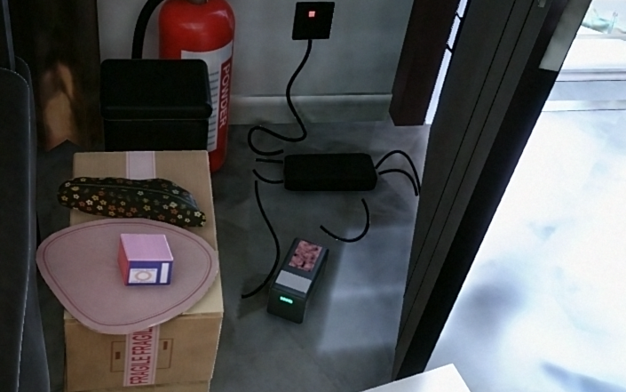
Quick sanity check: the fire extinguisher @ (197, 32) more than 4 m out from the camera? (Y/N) N
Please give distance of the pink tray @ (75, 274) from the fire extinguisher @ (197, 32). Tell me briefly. Estimated: 0.69 m.
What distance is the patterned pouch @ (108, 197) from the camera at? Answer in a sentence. Its depth is about 1.29 m.
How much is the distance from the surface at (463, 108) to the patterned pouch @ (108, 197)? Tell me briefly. Approximately 0.71 m.
